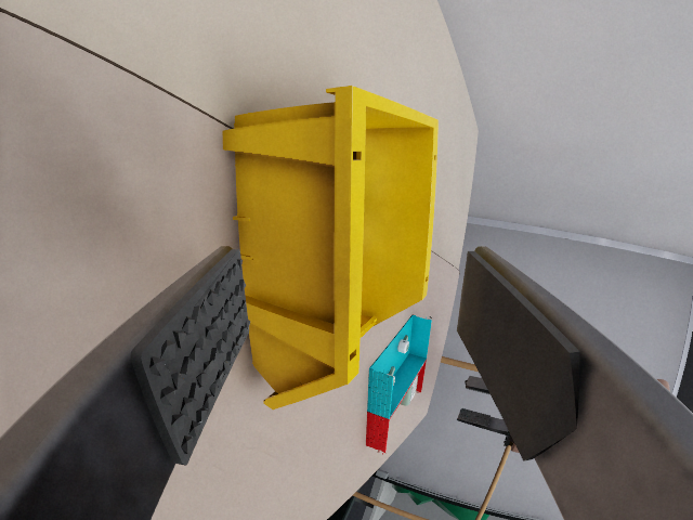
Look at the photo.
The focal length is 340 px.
Straight-line distance, the yellow bin at (373, 205) to pixel (646, 457): 0.216 m.
The yellow bin at (373, 205) appears at a camera distance of 0.230 m.
Between pixel (446, 382) and pixel (646, 457), the nearer to the camera turns out to be pixel (646, 457).
Looking through the camera, pixel (382, 300) is about 0.247 m away.
Out of pixel (80, 82) and pixel (534, 212), the one further from the camera is pixel (534, 212).
